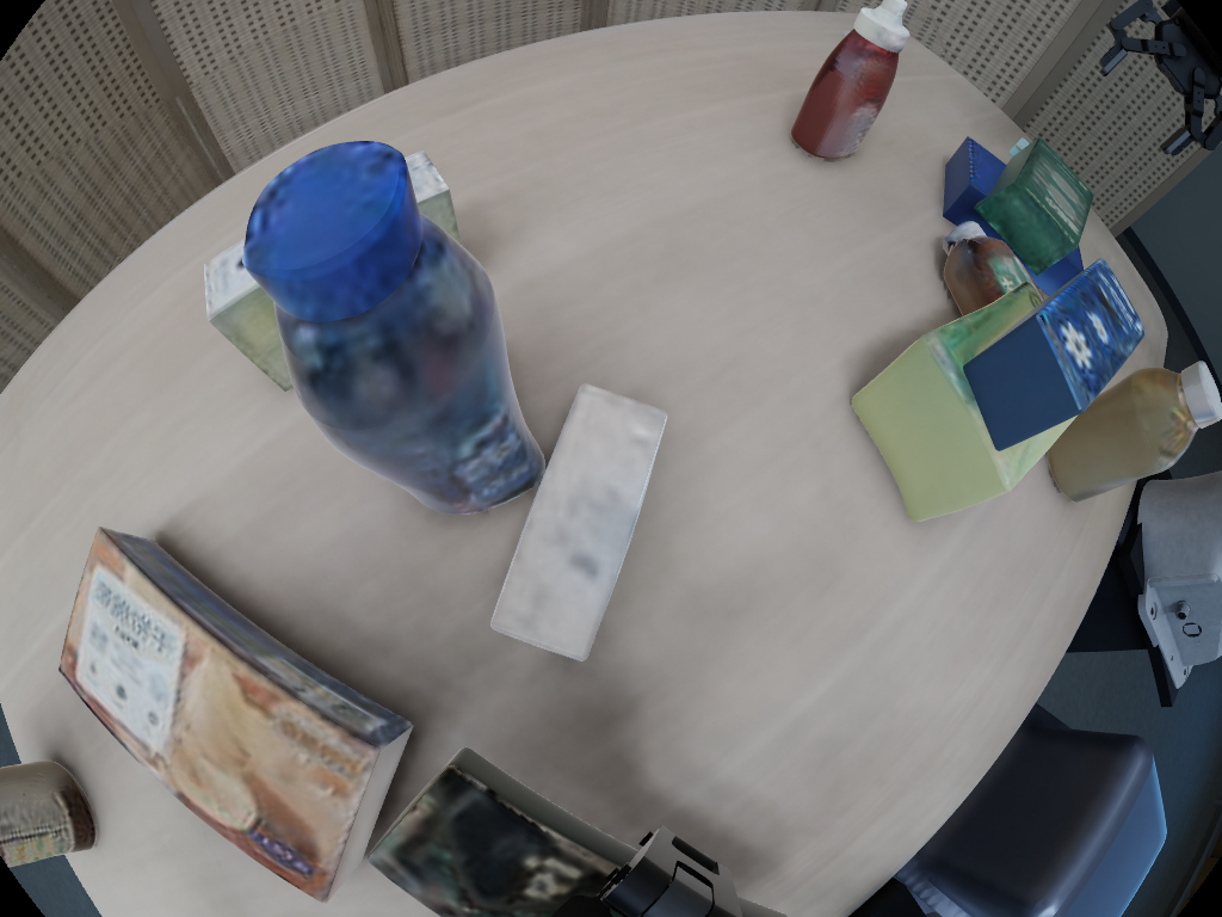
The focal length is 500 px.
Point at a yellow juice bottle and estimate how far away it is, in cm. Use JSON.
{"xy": [1137, 407], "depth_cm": 19.8}
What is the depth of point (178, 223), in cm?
27.7
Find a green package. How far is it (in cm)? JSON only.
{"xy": [1047, 227], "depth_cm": 26.8}
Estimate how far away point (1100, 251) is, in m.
0.403
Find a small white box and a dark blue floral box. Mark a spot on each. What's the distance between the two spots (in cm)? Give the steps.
Small white box: at (588, 552), depth ≈ 17.8 cm
Dark blue floral box: at (1081, 315), depth ≈ 14.9 cm
Offset across the image ≈ 24.1 cm
Depth offset = 17.8 - 14.9 = 2.9 cm
Total distance = √(offset across the image² + depth offset²) = √(24.1² + 2.9²) = 24.3 cm
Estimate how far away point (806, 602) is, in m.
0.242
